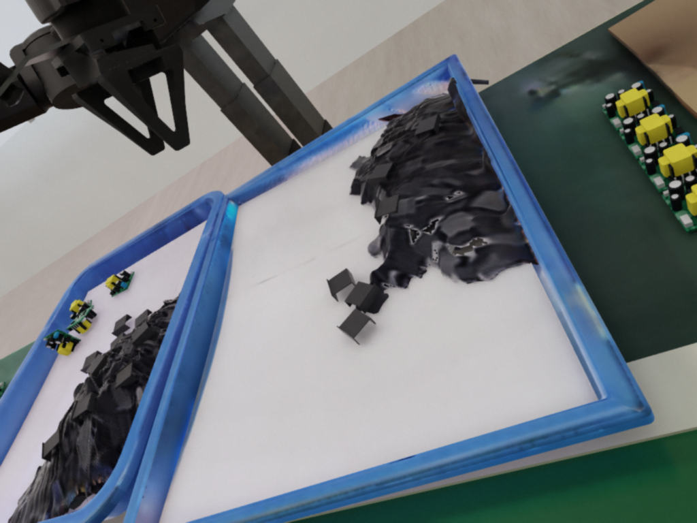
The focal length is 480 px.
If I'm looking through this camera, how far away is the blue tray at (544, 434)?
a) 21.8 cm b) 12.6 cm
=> a
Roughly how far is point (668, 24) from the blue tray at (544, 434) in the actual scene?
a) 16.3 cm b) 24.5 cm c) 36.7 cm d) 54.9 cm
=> c
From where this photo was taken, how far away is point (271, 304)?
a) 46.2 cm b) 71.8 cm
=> a
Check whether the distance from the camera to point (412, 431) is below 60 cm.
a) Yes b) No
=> a
